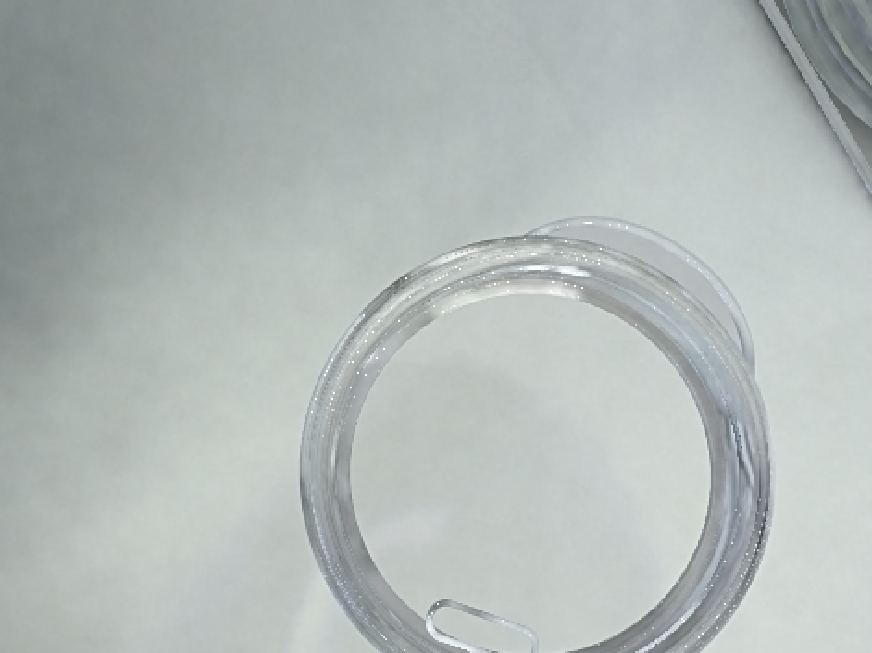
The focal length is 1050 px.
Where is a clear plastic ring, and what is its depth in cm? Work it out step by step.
Pixel: (606, 454)
Edge pixels: (304, 521), (770, 422)
Size in the image = sqrt((770 - 304)^2 + (521 - 422)^2) = 476 px
True size: about 8.0 cm
Depth = focal length * true size / size in the image = 1050 * 8.0 / 476 = 17.6 cm
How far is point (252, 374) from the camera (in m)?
0.20
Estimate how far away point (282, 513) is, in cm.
19.3
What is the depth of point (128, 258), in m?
0.20
